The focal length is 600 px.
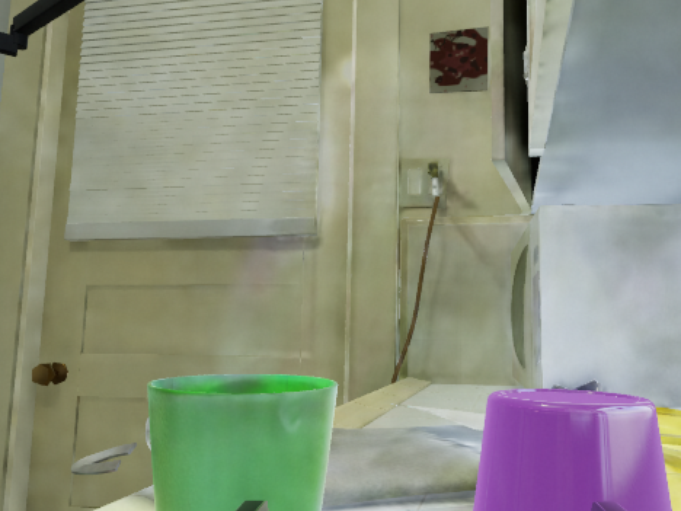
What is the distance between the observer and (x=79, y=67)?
1638 millimetres

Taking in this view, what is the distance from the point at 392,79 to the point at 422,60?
8.2cm

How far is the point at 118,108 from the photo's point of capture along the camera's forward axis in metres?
1.556

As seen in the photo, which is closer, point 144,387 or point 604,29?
point 604,29

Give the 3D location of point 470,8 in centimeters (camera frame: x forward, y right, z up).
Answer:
(131.6, 29.2, 55.1)

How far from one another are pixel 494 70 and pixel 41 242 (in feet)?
3.993

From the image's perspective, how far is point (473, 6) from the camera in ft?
4.313

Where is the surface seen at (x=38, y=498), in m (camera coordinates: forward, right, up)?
(1.508, -0.706, -0.575)

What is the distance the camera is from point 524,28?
1.142 meters

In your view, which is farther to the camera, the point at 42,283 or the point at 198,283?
the point at 42,283

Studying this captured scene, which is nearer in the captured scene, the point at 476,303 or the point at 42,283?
the point at 476,303

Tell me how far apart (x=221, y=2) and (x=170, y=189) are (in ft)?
1.568

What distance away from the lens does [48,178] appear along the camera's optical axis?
1599mm

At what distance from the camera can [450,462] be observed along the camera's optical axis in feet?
1.317

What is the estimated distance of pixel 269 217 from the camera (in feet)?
4.596

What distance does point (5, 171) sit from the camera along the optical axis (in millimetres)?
1582

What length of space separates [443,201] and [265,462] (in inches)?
43.06
